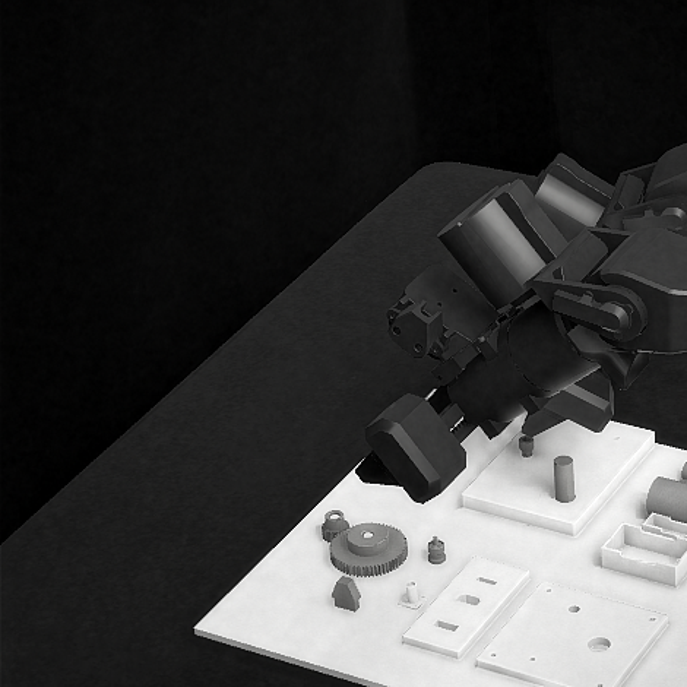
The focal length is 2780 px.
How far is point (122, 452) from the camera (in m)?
2.414
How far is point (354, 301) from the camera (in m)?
2.615
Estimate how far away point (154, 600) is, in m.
2.223
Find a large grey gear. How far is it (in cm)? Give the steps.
Pixel: (367, 556)
Edges: (330, 554), (407, 545)
Size in pixels = √((407 - 330)² + (554 - 545)²) = 78 px
Actual size ≈ 6.2 cm
Depth = focal length · actual size / size in pixels = 2780 · 6.2 / 78 = 221.0 cm
